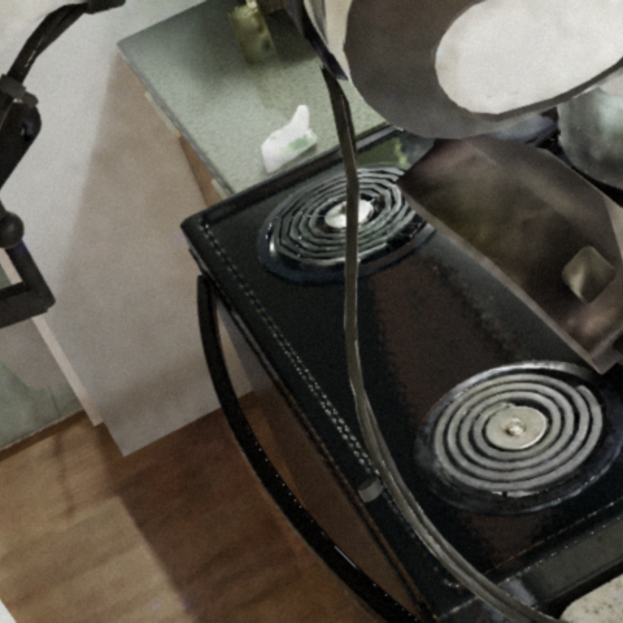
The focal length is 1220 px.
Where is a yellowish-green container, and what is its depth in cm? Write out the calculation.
Position in the image: (253, 24)
Edge pixels: (241, 5), (262, 62)
Size in pixels = √((262 - 241)² + (62 - 5)²) = 61 px
Actual size ≈ 9.6 cm
Depth = focal length × actual size / size in pixels = 1220 × 9.6 / 61 = 192.0 cm
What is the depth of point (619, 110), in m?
0.468
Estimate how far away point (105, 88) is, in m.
2.291
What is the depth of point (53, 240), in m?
2.393
